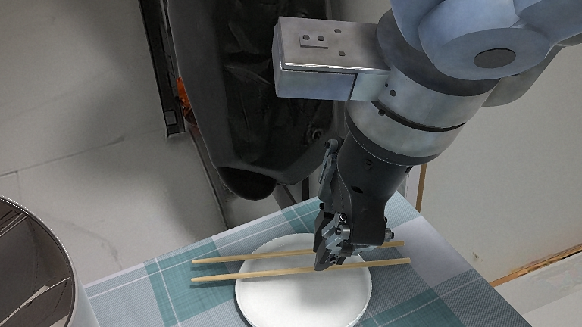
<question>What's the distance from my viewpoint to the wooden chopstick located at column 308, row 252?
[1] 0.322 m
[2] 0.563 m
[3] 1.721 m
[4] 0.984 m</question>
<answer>[2]</answer>
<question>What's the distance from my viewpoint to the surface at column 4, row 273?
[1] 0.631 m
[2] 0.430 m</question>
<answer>[2]</answer>
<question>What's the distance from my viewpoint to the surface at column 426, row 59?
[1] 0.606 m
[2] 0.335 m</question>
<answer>[2]</answer>
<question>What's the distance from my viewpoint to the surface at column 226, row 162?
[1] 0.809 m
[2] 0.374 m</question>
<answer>[1]</answer>
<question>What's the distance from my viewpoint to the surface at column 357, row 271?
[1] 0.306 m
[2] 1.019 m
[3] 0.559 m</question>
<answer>[3]</answer>
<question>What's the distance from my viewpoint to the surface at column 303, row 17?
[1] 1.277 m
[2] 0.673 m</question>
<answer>[2]</answer>
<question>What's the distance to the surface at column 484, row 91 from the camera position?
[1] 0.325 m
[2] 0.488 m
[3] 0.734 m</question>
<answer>[1]</answer>
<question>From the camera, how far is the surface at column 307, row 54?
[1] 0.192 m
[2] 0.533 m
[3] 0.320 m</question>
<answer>[3]</answer>
